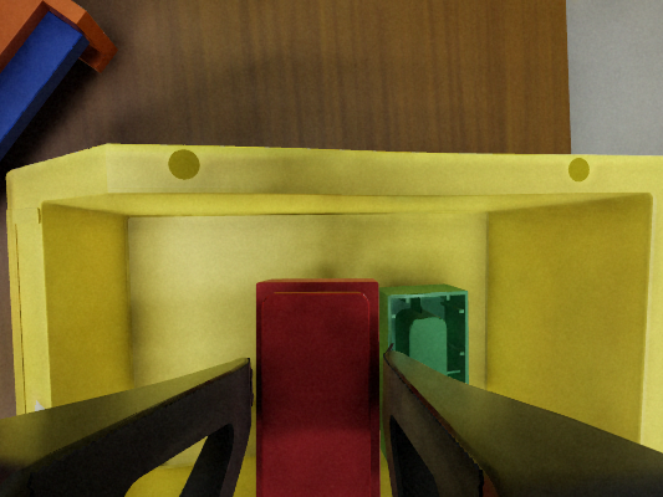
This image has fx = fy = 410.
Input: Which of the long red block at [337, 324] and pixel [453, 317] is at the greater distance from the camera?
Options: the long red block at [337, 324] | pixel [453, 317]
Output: pixel [453, 317]
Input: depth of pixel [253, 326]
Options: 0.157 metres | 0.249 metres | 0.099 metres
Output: 0.157 metres
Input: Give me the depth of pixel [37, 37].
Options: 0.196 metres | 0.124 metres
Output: 0.124 metres
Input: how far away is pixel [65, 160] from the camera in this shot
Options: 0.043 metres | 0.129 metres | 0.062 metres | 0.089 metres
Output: 0.089 metres
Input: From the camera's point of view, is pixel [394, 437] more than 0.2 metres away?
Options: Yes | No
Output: No
